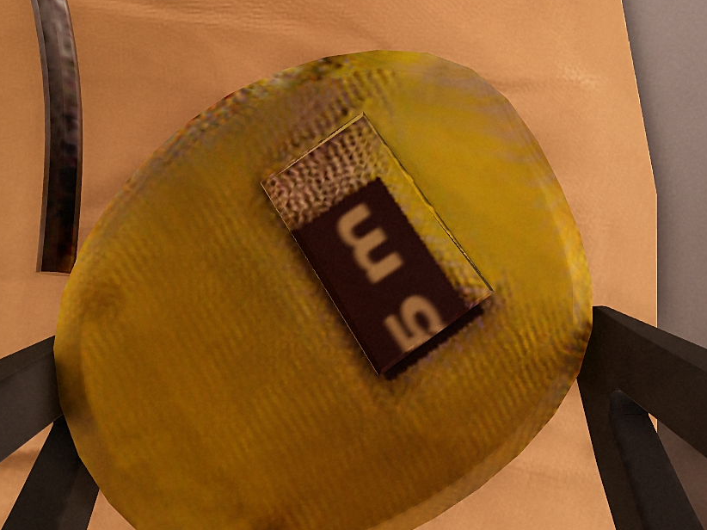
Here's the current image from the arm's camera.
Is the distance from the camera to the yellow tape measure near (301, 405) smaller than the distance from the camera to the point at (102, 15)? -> Yes
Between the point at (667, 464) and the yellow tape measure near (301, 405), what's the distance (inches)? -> 2.1
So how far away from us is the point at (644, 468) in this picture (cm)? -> 9.0
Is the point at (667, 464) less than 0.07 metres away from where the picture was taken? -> No
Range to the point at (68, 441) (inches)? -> 3.8
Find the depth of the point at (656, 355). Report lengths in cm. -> 8.0
